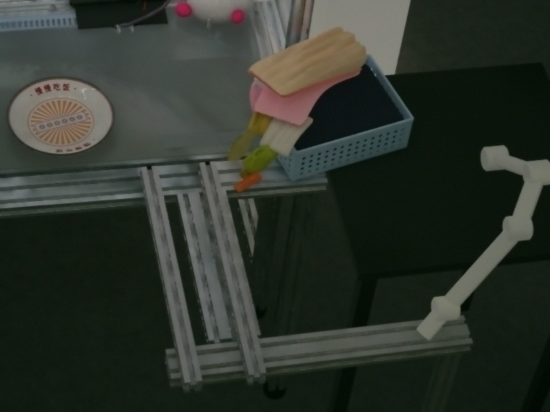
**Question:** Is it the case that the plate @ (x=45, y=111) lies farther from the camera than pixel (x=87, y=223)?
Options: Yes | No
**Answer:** No

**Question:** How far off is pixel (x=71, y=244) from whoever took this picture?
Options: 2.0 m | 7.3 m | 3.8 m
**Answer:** 3.8 m

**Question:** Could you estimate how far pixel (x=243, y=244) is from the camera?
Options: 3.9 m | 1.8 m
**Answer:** 3.9 m

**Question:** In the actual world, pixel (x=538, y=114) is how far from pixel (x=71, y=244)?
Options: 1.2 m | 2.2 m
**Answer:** 1.2 m

